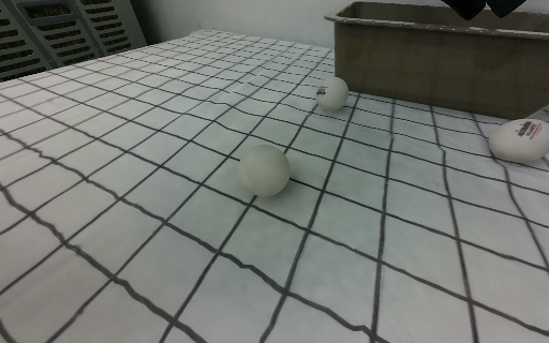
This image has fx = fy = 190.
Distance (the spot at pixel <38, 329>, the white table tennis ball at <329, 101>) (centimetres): 28.2
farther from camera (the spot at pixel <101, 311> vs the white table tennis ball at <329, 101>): white table tennis ball at <329, 101>
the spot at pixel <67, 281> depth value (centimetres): 11.1
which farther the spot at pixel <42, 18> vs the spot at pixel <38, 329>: spot at pixel <42, 18>
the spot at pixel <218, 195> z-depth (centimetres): 15.5
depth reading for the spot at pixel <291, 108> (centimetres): 25.0
